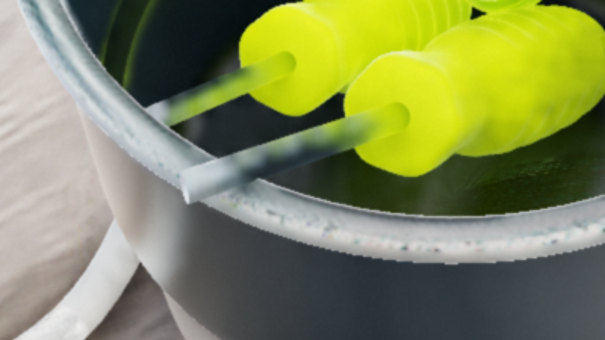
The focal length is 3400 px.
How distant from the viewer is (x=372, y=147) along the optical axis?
0.647 m

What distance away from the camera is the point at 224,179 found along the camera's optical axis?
1.888ft

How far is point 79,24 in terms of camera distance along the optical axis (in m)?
0.666

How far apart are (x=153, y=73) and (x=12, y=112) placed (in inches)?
1.95

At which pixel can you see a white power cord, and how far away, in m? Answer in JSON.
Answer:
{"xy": [65, 316], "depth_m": 0.710}

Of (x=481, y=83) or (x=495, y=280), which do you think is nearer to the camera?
(x=495, y=280)

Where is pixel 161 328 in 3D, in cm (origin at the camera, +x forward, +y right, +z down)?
(72.0, -3.0, 3.4)

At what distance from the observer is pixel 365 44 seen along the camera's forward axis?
26.70 inches

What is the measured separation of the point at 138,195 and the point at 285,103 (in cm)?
4.7

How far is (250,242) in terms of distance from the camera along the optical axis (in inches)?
23.90

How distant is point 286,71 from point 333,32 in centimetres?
1.2

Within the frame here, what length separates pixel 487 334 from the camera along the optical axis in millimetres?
619

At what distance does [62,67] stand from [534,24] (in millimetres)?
124

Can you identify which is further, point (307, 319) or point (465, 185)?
point (465, 185)

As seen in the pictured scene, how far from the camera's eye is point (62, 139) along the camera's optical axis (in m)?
0.746

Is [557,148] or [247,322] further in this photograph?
[557,148]

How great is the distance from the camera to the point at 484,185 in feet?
2.372

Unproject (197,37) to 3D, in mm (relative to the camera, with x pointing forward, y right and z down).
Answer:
(730, -23, -29)
